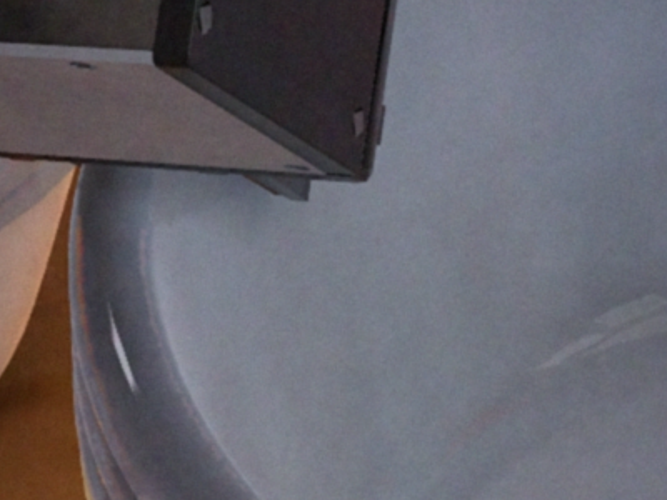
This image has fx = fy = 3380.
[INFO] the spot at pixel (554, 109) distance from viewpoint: 0.765m
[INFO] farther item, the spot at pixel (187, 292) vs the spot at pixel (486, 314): The spot at pixel (486, 314)
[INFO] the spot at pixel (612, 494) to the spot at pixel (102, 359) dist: 0.197m
